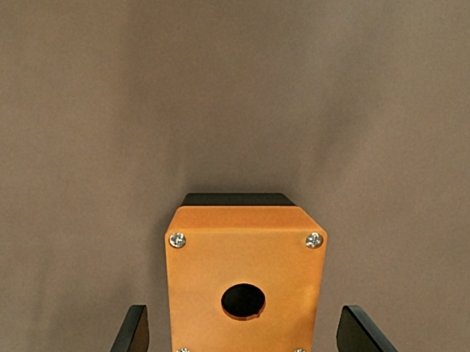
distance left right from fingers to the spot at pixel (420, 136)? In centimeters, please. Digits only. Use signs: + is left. -12.1
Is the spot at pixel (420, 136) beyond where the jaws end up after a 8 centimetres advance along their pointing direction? no
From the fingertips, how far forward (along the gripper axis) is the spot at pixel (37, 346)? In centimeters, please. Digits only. 6.4
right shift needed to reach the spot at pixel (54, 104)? no
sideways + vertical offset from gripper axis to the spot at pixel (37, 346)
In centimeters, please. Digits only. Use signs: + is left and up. (16.6, -9.9)
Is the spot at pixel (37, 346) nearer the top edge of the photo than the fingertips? no
